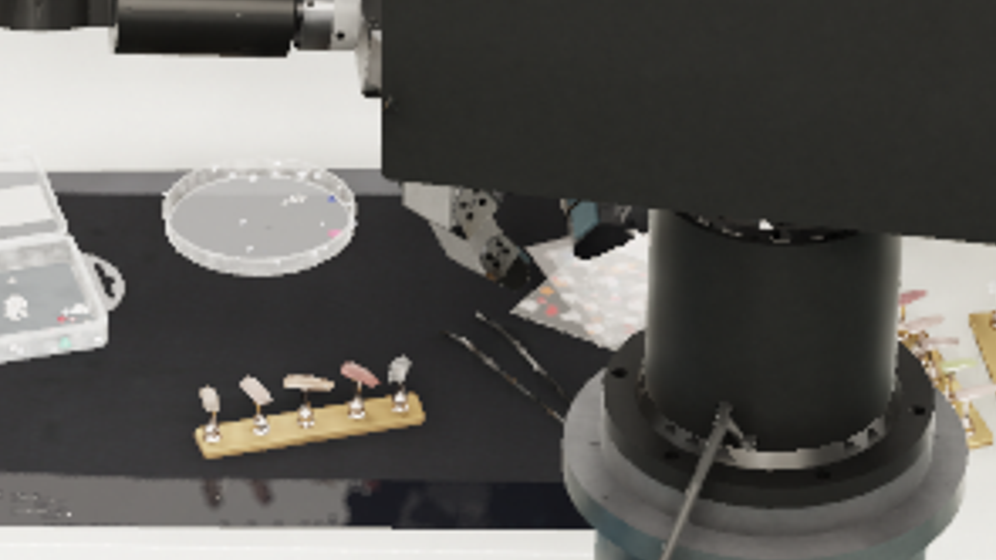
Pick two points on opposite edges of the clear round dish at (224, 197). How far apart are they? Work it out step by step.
Physical size ≈ 10.3 cm
Edge pixels: (165, 228), (353, 204)
Size in pixels = sqrt((353 - 165)^2 + (228 - 204)^2) = 190 px
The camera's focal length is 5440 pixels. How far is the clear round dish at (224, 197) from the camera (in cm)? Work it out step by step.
Distance = focal length * physical size / size in pixels = 5440 * 10.3 / 190 = 294.9 cm
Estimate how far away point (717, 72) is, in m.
2.022
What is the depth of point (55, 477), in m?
2.675
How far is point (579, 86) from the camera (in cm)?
203.7
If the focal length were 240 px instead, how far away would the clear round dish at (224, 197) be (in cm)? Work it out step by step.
Distance = focal length * physical size / size in pixels = 240 * 10.3 / 190 = 13.0 cm
